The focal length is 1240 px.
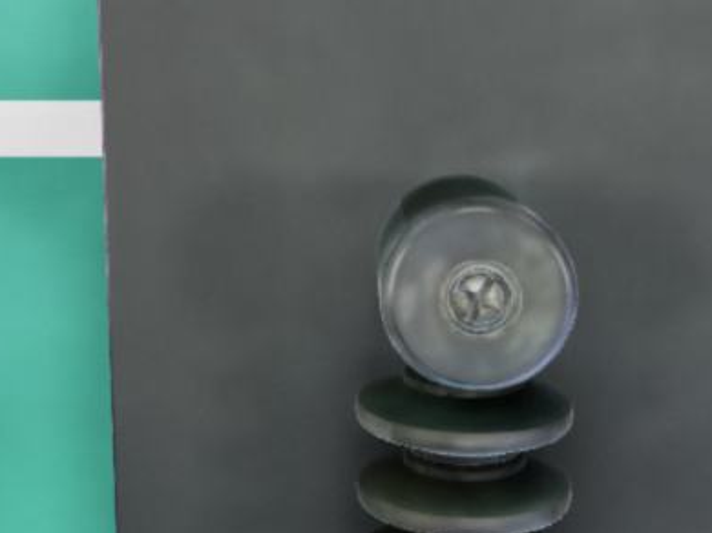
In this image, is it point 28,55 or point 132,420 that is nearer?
point 132,420

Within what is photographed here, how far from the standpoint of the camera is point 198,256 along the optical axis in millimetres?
198

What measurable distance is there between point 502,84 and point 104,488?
0.601 feet

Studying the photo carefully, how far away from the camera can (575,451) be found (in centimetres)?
20.4

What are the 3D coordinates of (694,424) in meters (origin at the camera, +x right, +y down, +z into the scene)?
(0.055, 0.026, 0.203)

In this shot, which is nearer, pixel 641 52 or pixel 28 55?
pixel 641 52

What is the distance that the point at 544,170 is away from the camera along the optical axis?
0.640 feet

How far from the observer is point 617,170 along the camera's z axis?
195 millimetres

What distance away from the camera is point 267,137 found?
194 millimetres

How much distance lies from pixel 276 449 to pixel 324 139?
0.05m

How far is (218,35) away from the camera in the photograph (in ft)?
0.63

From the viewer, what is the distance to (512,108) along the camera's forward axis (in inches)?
7.61

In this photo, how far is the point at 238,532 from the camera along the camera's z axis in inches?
8.11

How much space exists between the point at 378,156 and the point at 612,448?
0.06 metres

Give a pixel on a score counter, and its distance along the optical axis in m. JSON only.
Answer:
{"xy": [501, 289], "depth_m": 0.165}

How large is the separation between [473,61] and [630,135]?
2.7cm

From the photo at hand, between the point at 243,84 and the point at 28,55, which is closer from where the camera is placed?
the point at 243,84

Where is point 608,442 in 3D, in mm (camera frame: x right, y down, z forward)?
(41, 29, 203)
